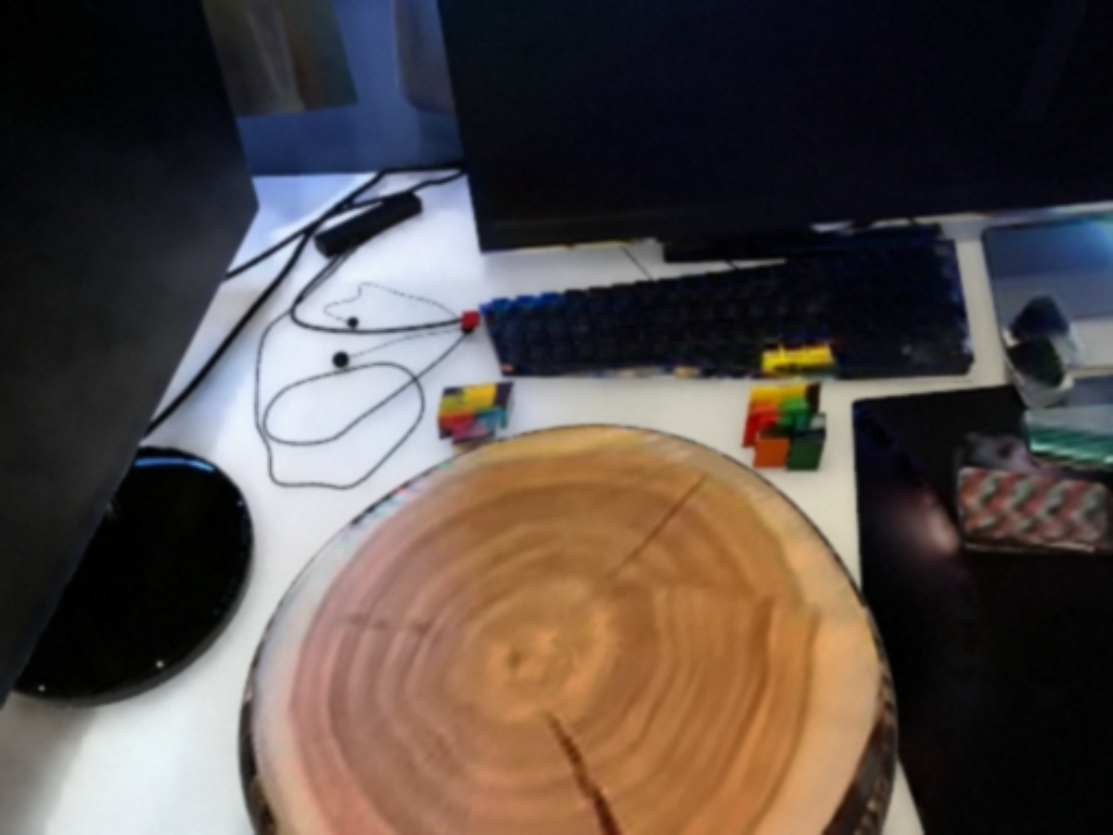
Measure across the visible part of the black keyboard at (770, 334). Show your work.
True size ≈ 38.6 cm
Edge pixels: (500, 370), (967, 309)
Apparent size = √((967 - 500)² + (370 - 309)²) = 471 px
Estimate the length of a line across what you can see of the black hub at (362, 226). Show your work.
True size ≈ 11.0 cm
Edge pixels: (315, 249), (421, 198)
Apparent size = √((421 - 315)² + (249 - 198)²) = 118 px
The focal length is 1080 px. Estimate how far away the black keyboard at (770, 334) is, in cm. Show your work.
Distance = focal length · true size / apparent size = 1080 · 38.6 / 471 = 88.5 cm
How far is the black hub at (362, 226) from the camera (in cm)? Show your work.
Distance = focal length · true size / apparent size = 1080 · 11.0 / 118 = 100.7 cm
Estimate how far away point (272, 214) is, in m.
1.01
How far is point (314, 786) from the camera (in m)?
0.56
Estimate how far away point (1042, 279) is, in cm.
91.9
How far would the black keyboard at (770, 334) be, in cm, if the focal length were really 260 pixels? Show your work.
Distance = focal length · true size / apparent size = 260 · 38.6 / 471 = 21.3 cm
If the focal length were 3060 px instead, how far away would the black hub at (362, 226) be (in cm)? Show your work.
Distance = focal length · true size / apparent size = 3060 · 11.0 / 118 = 285.3 cm
